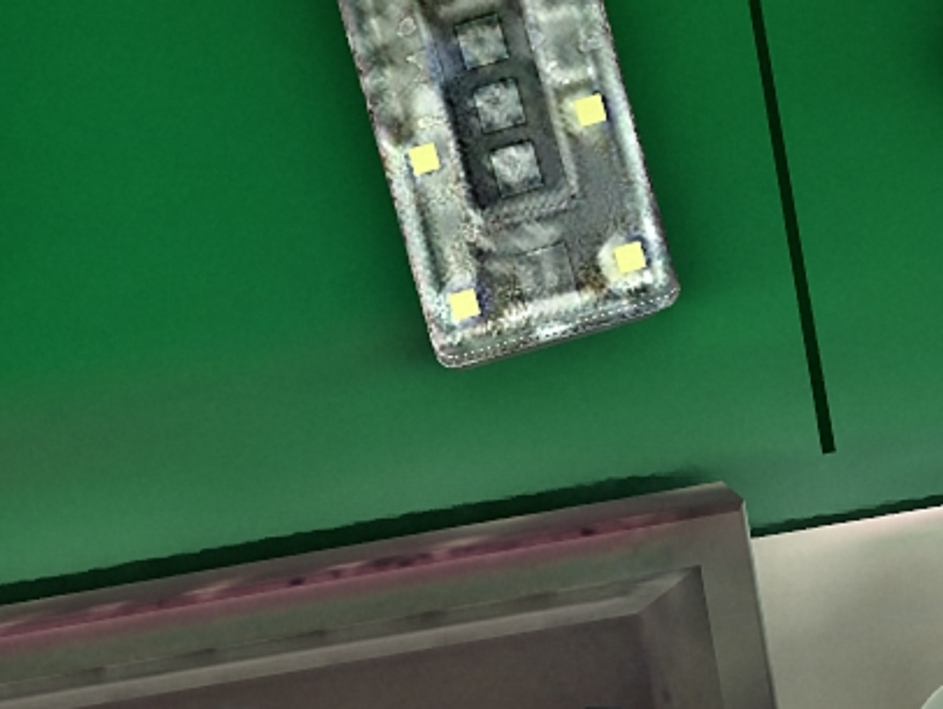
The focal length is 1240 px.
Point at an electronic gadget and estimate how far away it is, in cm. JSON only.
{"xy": [533, 89], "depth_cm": 20.9}
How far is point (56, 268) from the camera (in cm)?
23.8
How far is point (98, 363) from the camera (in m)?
0.238
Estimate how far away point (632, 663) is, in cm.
22.0
